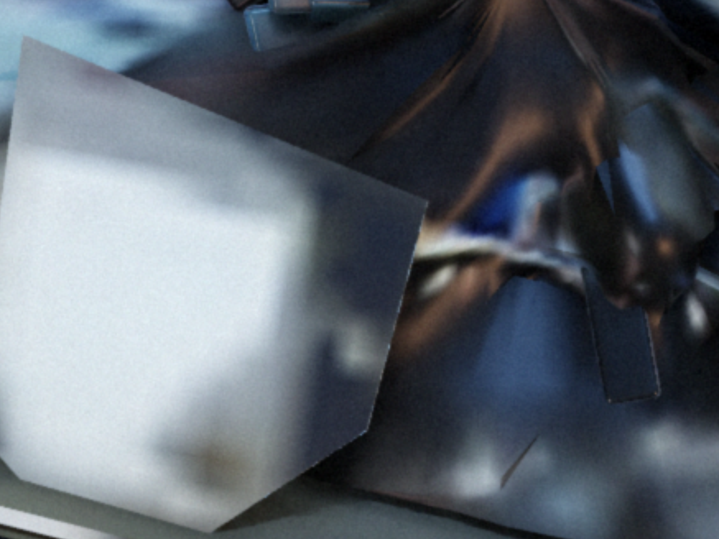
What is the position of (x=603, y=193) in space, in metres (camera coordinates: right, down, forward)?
(0.066, -0.021, 0.291)

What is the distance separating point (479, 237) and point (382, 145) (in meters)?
0.035

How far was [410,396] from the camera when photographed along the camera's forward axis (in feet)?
1.000

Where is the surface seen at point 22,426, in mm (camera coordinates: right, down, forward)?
(-79, 39, 286)

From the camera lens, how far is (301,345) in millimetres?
267

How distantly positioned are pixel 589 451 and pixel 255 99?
5.09 inches

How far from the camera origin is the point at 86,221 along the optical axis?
0.927 feet

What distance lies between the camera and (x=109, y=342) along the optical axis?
280 millimetres

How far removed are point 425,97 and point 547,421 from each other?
9.4cm

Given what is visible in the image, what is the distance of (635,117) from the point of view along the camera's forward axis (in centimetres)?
29.4

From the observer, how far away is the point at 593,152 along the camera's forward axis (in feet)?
0.953

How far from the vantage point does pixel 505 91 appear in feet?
0.935

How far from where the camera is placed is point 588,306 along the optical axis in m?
0.303

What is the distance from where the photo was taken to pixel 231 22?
0.323 m

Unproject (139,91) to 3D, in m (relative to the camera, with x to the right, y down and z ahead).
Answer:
(-0.049, -0.041, 0.280)
